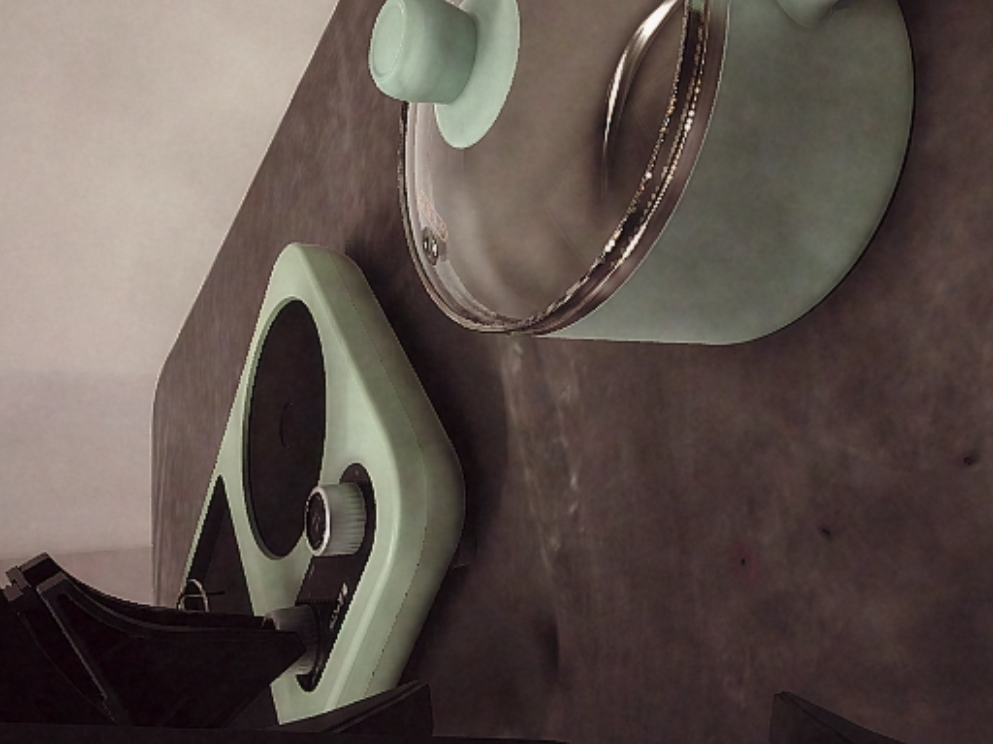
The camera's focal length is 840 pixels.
> find the forward offset of the clear pot lid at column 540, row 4 from the fingertips along the tool axis
I need it in inches.
Counting only the direction the gripper points, the clear pot lid is ahead of the jaw tips by 5.0 inches.
> find the forward offset of the mint green pot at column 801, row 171 from the fingertips along the tool axis
I need it in inches.
Counting only the direction the gripper points, the mint green pot is ahead of the jaw tips by 4.4 inches.
> find the forward offset of point column 792, row 254 from the fingertips along the tool axis
I need it in inches.
Counting only the direction the gripper points, point column 792, row 254 is ahead of the jaw tips by 4.7 inches.
> find the forward offset of point column 677, row 551 from the fingertips along the tool axis
I need it in inches.
Counting only the direction the gripper points, point column 677, row 551 is ahead of the jaw tips by 5.5 inches.
> find the forward offset of point column 590, row 415 from the fingertips along the tool axis
I need it in inches.
Counting only the direction the gripper points, point column 590, row 415 is ahead of the jaw tips by 8.0 inches.
> What translation, sideways and vertical only, points the jaws at the mint green pot, in inches?
Along its own axes, the gripper should go toward the mint green pot by 2.0 inches to the right and 2.6 inches up.
